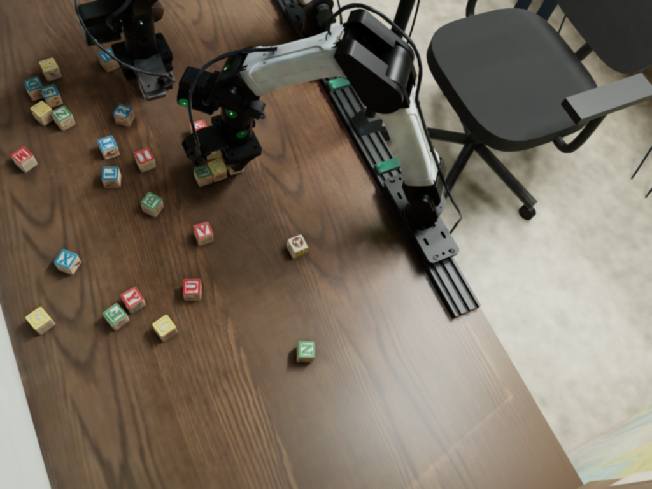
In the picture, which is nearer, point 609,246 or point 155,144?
point 155,144

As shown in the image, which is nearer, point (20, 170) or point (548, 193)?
point (20, 170)

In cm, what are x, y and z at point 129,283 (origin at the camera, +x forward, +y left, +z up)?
(108.2, 35.6, -7.1)

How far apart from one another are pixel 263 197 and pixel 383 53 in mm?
433

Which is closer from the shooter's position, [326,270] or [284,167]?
[326,270]

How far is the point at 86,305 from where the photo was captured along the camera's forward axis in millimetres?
1054

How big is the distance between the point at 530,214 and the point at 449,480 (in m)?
1.329

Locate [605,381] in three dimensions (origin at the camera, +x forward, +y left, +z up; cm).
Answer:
(193.2, -90.3, -44.4)

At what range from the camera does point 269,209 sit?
3.905 feet

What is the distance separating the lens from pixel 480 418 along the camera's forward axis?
1.066 m

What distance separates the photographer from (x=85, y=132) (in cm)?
120.7

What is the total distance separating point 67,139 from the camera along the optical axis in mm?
1194

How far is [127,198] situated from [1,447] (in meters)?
0.526

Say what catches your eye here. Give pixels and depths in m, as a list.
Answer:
- yellow block (39,324): 0.999 m
- office chair (491,63): 1.816 m

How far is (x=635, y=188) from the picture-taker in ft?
7.551

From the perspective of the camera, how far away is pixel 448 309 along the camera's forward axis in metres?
1.144

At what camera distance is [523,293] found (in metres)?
2.031

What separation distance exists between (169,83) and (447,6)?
72.28 inches
